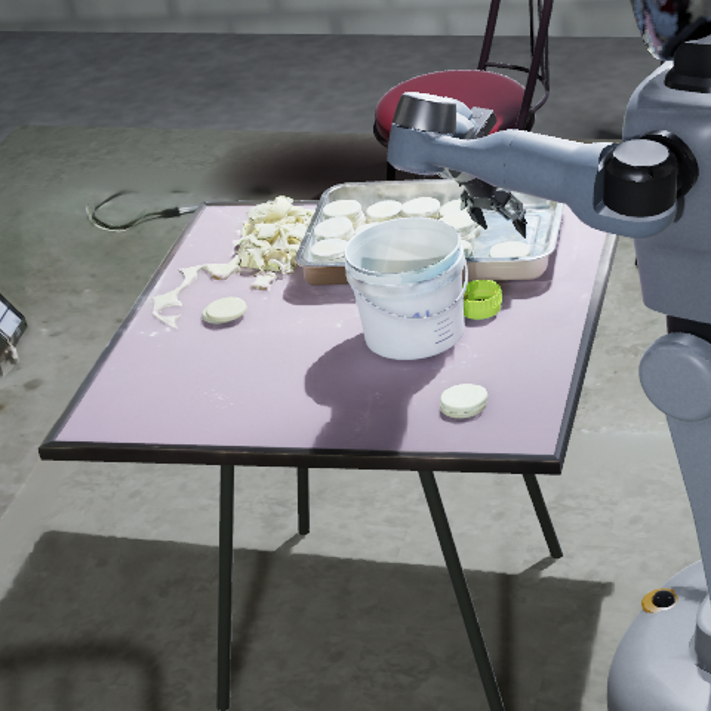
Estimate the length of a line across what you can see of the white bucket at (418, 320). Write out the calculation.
Real span: about 25.5 cm
Opposite edges: (395, 219), (425, 356)
Span in the image = sqrt((425 - 395)^2 + (356 - 219)^2) = 140 px
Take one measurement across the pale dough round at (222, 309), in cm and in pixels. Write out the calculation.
Real span: about 7.8 cm
Opposite edges: (205, 309), (246, 309)
Span in the image = 246 - 205 = 41 px
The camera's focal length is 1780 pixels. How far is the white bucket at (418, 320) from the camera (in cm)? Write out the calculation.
Distance from the camera = focal length * real span / span in the image = 1780 * 25.5 / 140 = 324.2 cm
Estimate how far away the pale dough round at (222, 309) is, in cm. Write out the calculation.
Distance from the camera = focal length * real span / span in the image = 1780 * 7.8 / 41 = 338.6 cm
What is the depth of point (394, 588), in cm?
367.5
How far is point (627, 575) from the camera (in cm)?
363.4
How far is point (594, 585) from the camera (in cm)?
361.7
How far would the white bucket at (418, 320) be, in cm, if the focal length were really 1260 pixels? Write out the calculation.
Distance from the camera = focal length * real span / span in the image = 1260 * 25.5 / 140 = 229.5 cm
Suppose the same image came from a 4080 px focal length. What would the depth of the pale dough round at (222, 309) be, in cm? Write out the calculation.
Distance from the camera = focal length * real span / span in the image = 4080 * 7.8 / 41 = 776.2 cm
